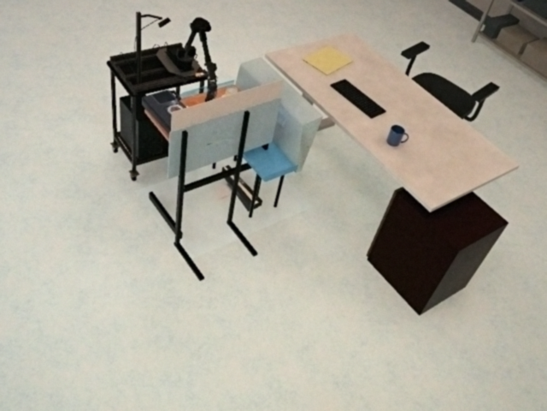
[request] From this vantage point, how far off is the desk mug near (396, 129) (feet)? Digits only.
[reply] 10.8
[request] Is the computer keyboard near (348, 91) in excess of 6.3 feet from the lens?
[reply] Yep
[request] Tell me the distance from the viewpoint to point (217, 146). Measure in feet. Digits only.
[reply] 10.2
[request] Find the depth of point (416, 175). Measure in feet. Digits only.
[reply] 10.4
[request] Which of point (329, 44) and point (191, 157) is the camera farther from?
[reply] point (329, 44)
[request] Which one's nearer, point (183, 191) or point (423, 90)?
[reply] point (183, 191)
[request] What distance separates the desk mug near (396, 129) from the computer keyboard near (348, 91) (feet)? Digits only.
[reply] 1.5
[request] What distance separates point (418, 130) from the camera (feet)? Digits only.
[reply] 11.3
